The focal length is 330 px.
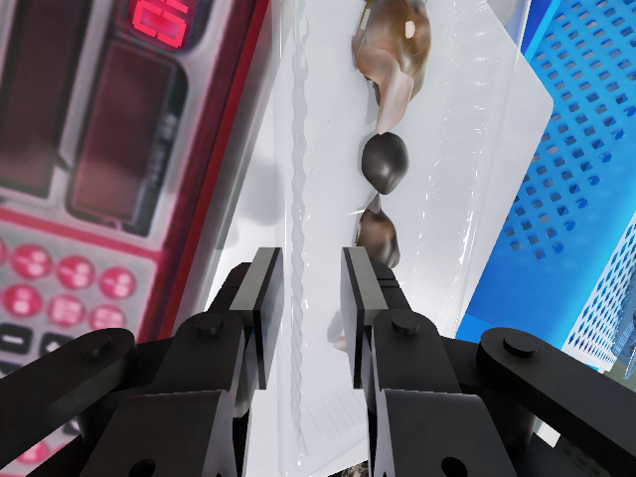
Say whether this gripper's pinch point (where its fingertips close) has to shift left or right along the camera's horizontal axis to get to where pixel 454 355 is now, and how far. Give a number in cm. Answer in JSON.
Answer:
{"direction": "right", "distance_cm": 2.8}

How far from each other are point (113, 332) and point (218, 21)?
0.413ft

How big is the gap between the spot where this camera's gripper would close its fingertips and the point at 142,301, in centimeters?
9.2

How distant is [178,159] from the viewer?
0.141 metres

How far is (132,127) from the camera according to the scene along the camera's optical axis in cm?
13.6

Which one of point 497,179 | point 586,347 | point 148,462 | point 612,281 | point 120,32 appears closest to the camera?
point 148,462

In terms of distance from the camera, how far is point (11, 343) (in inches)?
5.71

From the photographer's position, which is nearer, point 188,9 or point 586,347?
point 188,9

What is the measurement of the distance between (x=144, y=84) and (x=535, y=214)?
0.315 metres

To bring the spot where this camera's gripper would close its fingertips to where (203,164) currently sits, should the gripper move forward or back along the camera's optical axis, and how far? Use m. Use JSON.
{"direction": "forward", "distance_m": 0.041}

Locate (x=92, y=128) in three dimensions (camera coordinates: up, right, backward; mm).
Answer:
(44, -90, -133)

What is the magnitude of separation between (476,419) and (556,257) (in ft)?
0.992

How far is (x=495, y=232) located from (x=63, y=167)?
266 millimetres

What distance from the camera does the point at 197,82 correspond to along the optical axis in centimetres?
13.6

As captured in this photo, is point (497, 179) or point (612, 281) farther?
point (612, 281)

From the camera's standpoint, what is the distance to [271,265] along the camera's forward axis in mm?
89

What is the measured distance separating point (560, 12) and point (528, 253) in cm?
25.1

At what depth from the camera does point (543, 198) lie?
0.983 ft

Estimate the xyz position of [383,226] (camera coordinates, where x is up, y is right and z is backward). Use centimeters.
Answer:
(0.6, 3.1, -15.9)

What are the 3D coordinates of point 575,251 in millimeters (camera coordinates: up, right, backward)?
(-11, 211, -273)

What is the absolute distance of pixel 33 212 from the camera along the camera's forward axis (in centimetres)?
13.6

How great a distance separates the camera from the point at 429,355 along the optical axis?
0.056 metres

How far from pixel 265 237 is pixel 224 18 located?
0.290 ft

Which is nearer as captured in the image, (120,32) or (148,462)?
(148,462)

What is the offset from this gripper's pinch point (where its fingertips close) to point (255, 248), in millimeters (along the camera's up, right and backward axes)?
(10, -23, -32)

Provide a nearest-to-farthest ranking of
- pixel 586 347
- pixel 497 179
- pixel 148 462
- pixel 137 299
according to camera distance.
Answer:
pixel 148 462
pixel 137 299
pixel 497 179
pixel 586 347

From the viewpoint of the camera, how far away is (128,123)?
13.5 centimetres
